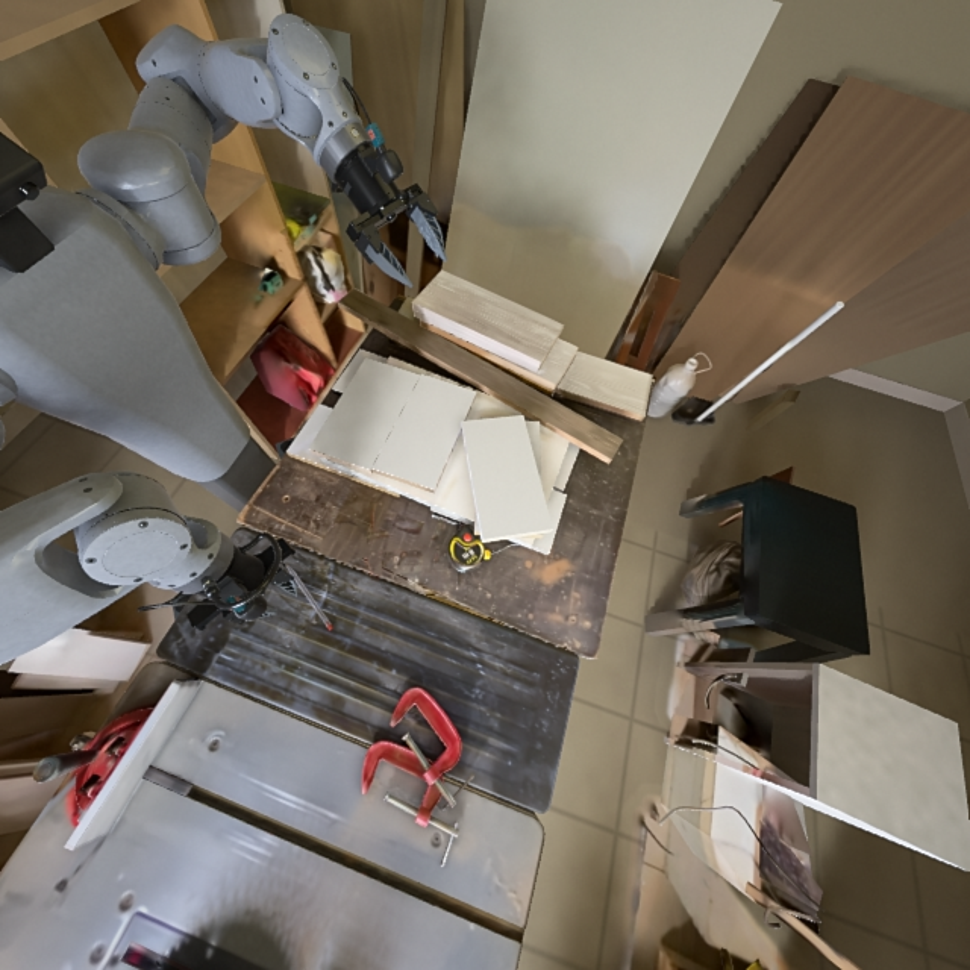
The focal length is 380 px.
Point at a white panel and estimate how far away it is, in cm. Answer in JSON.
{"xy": [506, 461], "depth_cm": 71.1}
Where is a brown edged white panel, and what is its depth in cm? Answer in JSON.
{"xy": [441, 409], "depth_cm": 76.8}
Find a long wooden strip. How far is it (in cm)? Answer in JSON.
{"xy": [366, 308], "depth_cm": 86.7}
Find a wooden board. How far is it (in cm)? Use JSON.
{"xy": [469, 302], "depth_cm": 82.5}
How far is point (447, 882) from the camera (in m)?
0.513
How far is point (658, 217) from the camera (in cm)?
123.3
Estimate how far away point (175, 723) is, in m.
0.556
